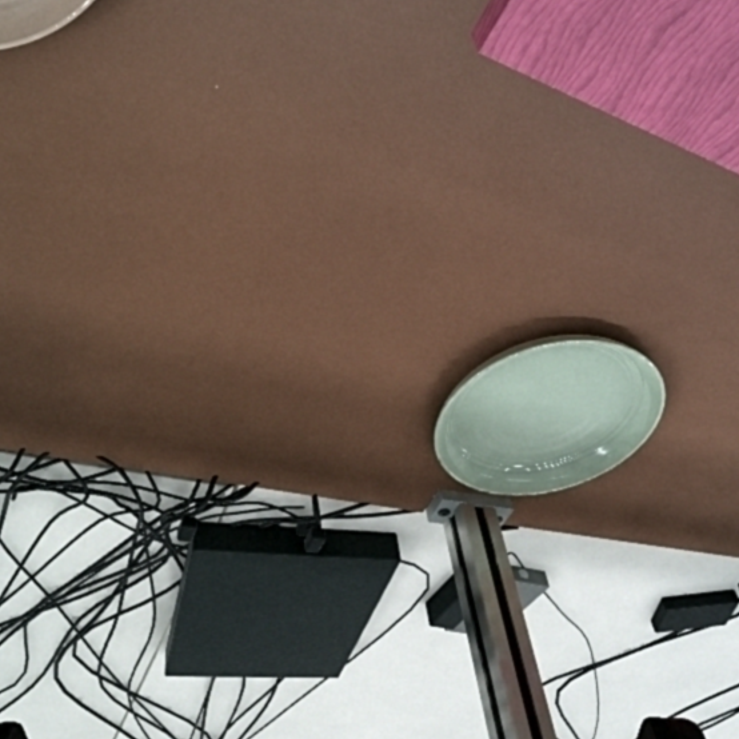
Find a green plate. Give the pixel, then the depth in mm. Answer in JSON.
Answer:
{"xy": [546, 408], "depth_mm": 757}

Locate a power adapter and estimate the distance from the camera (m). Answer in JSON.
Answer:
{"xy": [676, 608], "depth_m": 1.043}

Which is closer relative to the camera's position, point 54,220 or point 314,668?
point 54,220

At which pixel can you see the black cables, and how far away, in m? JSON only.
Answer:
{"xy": [206, 502], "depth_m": 0.762}

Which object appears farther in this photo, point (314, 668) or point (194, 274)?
point (314, 668)

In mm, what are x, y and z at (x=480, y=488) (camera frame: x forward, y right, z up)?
(798, 102, -110)

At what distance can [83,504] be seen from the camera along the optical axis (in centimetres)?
78.9

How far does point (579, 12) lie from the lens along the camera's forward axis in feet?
1.396

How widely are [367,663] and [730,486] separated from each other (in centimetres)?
49.2

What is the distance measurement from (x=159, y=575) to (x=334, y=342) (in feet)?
1.209

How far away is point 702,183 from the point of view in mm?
613

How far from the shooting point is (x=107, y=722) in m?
1.107

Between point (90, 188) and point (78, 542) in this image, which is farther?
point (78, 542)

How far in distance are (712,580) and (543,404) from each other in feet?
1.479

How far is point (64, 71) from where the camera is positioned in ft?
1.646

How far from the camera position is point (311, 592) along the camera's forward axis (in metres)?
0.883

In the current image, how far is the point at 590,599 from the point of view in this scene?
103.9cm

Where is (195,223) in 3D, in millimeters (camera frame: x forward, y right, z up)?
(585, -116, 97)

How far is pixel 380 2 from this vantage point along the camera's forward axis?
0.497 meters

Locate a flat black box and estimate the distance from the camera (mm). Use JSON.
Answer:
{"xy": [268, 584], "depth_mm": 862}

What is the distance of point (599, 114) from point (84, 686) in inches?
34.59
